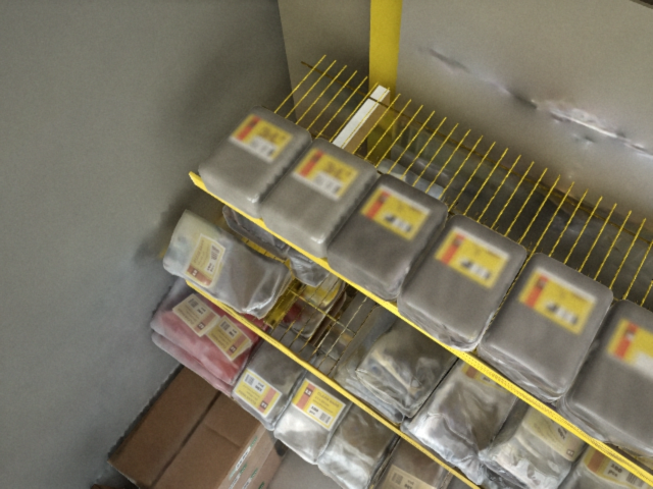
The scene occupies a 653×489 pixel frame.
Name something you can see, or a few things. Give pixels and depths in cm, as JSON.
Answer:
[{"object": "grey pack", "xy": [570, 301], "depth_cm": 81.6}]

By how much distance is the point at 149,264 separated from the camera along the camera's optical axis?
4.143 ft

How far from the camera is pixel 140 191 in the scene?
3.626 ft

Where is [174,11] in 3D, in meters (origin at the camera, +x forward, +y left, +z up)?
(0.945, 0.249, 0.382)

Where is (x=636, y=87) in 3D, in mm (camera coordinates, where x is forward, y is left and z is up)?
(774, -416, 212)

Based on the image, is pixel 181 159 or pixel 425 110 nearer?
pixel 425 110

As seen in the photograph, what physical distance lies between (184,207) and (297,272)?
304 mm

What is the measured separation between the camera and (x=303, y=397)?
1.22m

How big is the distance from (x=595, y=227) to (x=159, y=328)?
96.3cm

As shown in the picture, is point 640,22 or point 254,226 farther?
point 254,226

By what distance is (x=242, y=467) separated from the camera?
5.467ft

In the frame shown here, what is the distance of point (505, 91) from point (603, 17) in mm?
212

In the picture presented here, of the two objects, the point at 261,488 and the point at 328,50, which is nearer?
the point at 328,50

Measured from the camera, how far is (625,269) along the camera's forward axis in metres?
1.09

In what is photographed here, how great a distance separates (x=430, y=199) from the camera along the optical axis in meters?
0.90

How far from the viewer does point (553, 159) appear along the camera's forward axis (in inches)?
38.54

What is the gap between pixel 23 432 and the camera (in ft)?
3.87

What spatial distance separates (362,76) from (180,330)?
705 mm
